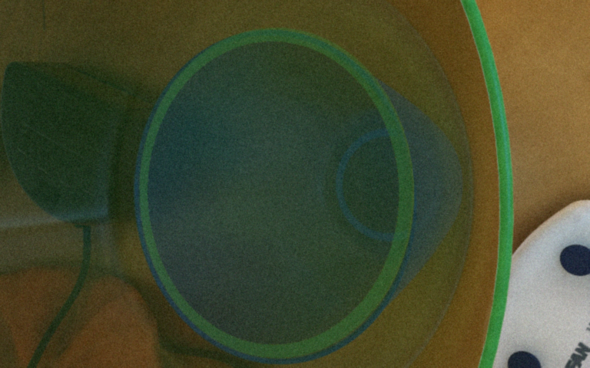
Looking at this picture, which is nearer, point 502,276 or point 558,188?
point 502,276

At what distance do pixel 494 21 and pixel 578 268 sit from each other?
84mm

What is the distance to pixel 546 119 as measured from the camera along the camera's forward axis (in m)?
0.167

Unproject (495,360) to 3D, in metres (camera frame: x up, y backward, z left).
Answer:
(-0.049, -0.148, -0.055)

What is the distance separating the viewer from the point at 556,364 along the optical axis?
140 mm

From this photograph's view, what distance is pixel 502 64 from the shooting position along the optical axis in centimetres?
17.3

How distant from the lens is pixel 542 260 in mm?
141

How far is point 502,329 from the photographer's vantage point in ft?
0.481

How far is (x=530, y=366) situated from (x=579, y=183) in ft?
0.190

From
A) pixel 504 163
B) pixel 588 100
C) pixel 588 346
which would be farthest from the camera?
pixel 588 100

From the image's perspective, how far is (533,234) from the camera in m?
0.147

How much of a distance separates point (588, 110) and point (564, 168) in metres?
0.019

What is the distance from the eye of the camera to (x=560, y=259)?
0.138 m

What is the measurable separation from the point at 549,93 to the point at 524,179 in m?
0.028

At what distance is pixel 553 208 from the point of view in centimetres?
16.7

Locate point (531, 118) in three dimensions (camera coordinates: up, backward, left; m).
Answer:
(0.021, -0.169, -0.075)

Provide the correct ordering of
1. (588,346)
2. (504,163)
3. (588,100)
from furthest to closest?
(588,100)
(588,346)
(504,163)

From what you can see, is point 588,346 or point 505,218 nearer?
point 505,218

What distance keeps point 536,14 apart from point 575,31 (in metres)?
0.013

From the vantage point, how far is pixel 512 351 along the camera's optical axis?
0.478 ft

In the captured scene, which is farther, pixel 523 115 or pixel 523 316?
pixel 523 115

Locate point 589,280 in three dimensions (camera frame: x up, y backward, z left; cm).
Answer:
(-2.5, -13.6, -7.5)

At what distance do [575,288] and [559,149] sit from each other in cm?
4.8
